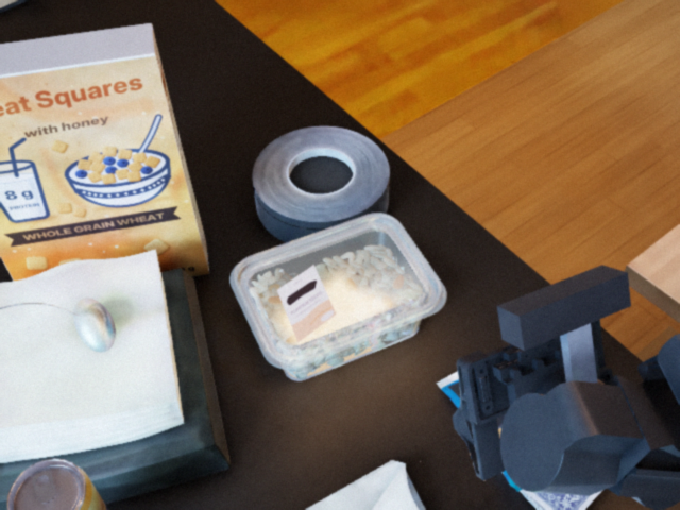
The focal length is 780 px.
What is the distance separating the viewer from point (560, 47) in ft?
7.583

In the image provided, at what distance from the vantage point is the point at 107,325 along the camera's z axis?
0.690 m

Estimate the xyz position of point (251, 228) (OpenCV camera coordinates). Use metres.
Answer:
(-0.101, -0.030, 0.893)

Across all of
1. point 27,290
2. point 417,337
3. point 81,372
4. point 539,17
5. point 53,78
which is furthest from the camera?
point 539,17

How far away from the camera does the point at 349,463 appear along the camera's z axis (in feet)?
2.317

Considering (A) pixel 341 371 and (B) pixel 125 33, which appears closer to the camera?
(B) pixel 125 33

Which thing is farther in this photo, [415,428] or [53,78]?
[415,428]

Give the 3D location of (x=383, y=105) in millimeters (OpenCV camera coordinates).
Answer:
(119, -412, 2163)

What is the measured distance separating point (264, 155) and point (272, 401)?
29.7cm

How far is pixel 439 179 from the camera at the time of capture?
77.77 inches

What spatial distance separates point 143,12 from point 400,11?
141.7cm

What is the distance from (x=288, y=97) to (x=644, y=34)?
1684mm

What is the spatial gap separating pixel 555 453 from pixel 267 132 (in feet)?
2.142

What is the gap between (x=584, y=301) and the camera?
1.715 feet

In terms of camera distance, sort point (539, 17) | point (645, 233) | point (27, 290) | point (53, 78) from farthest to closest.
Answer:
point (539, 17), point (645, 233), point (27, 290), point (53, 78)

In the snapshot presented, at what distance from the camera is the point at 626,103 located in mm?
2141

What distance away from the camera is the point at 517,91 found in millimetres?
2186

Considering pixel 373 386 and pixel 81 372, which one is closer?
pixel 81 372

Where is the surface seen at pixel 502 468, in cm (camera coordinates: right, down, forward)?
(12.3, 16.2, 59.6)

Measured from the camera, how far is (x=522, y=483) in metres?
0.464

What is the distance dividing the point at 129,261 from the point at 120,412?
15.7 cm

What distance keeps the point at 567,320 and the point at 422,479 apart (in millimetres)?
247

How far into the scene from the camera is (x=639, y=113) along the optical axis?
6.937 feet
